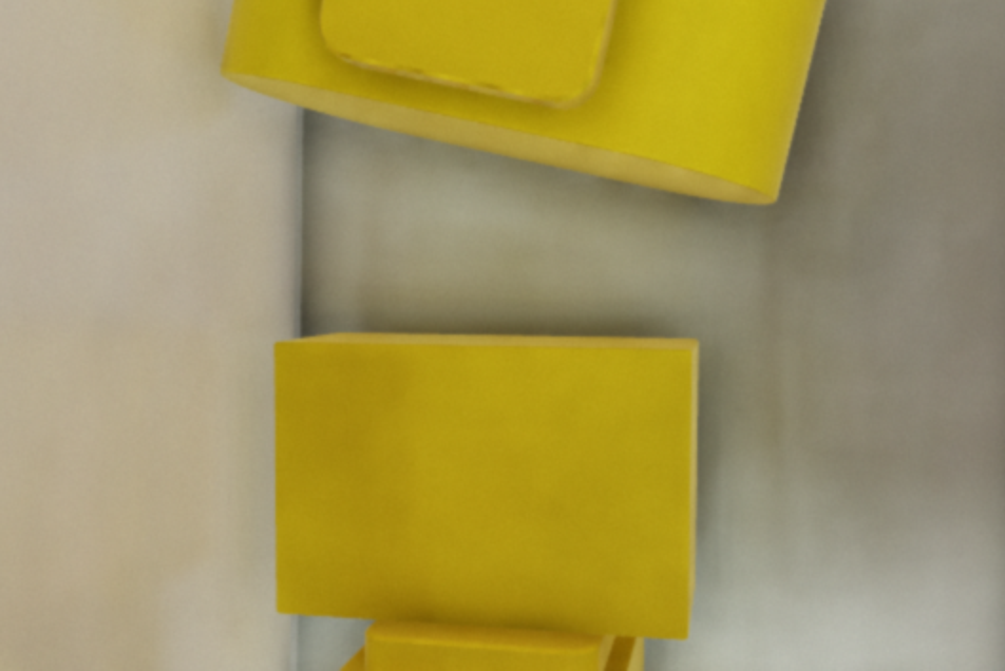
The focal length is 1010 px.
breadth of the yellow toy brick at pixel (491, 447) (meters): 0.03
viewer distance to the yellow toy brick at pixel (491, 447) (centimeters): 11
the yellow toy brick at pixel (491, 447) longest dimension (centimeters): 5
